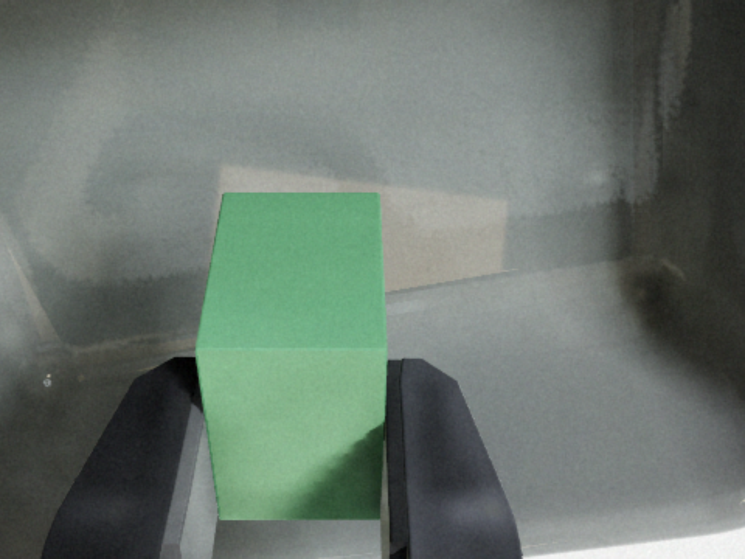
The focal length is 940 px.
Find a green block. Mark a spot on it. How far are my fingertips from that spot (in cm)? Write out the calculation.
Where the fingertips would meet: pixel (300, 404), depth ≈ 15.2 cm
Green block: pixel (312, 353), depth ≈ 12.6 cm
Ahead = object depth − fingertip depth = 12.6 − 15.2 = -2.6 cm
Right of the fingertips ≈ 0.3 cm
Down from the fingertips ≈ -1.0 cm
Straight-line distance = √(ahead² + right² + down²) = √((-2.6)² + 0.3² + (-1.0)²) = 2.8 cm
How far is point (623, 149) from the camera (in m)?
0.236
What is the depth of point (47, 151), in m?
0.234
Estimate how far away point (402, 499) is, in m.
0.122
